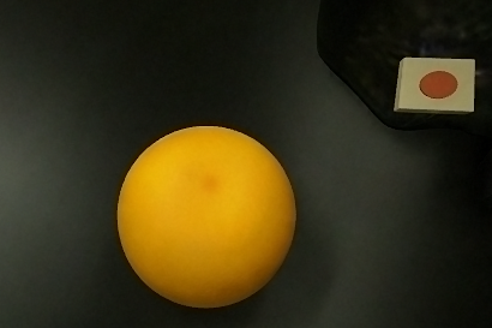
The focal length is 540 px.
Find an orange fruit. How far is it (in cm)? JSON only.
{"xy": [183, 228], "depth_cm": 20.4}
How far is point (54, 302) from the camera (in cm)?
24.0
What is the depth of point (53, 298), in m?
0.241
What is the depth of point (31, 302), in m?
0.239
